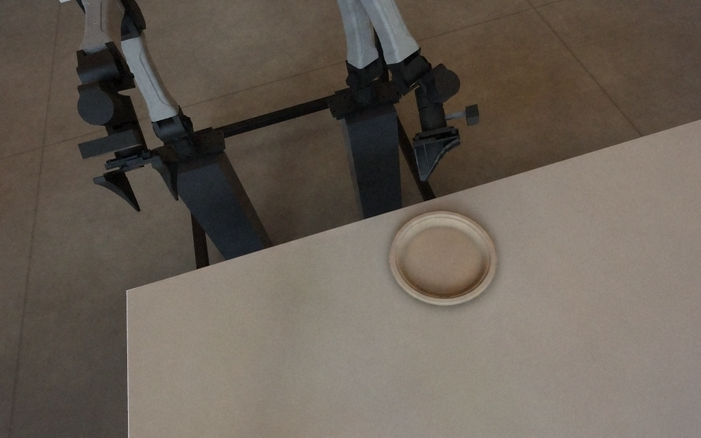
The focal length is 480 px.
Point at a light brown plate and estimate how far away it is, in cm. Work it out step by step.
Pixel: (465, 265)
Edge pixels: (388, 258), (497, 258)
Size in the image = 497 - 388 = 109 px
Actual size ≈ 22.9 cm
Depth = focal length · actual size / size in the image = 480 · 22.9 / 109 = 100.8 cm
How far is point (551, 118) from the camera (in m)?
2.19
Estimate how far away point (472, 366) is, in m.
0.92
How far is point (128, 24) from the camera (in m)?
1.02
